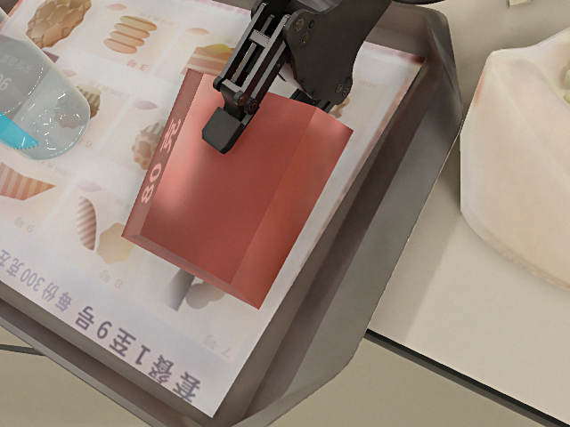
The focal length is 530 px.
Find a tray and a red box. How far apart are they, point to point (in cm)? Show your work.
Tray: at (295, 351), depth ≈ 27.8 cm
Red box: at (272, 189), depth ≈ 26.1 cm
Gap in the image plane ≈ 8.5 cm
Depth gap = 27.8 - 26.1 = 1.7 cm
Straight-line distance = √(gap in the image plane² + depth gap²) = √(8.5² + 1.7²) = 8.7 cm
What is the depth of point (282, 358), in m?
0.284
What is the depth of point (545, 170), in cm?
25.5
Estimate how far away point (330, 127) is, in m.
0.266
